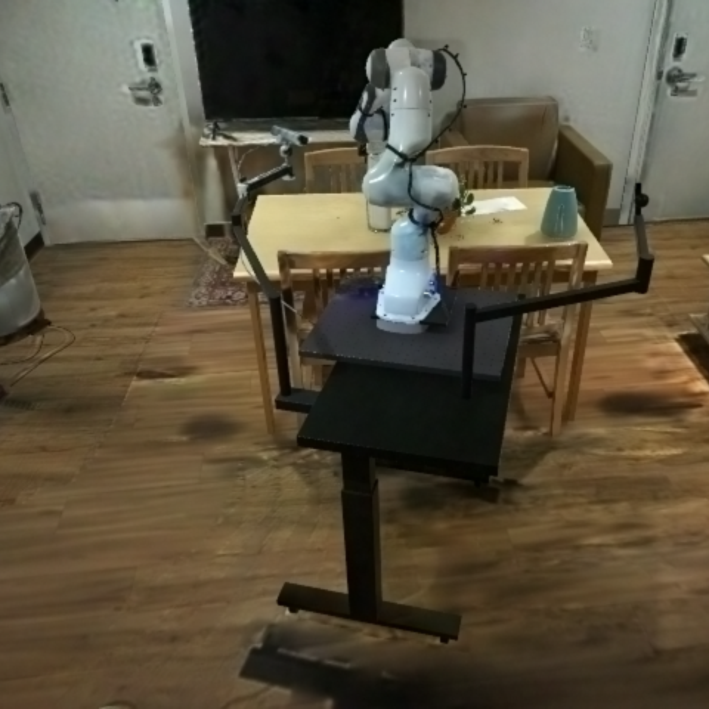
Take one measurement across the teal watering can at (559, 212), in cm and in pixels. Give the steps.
Physical size ≈ 19.0 cm
Edges: (559, 186), (559, 238)
Apparent size = 238 - 186 = 52 px
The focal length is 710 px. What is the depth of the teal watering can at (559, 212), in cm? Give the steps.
Depth = focal length * physical size / apparent size = 710 * 19.0 / 52 = 259.4 cm
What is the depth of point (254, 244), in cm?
261.6
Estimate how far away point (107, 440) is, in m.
2.823
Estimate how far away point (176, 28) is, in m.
3.796
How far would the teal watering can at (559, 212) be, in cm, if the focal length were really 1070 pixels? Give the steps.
Depth = focal length * physical size / apparent size = 1070 * 19.0 / 52 = 391.0 cm
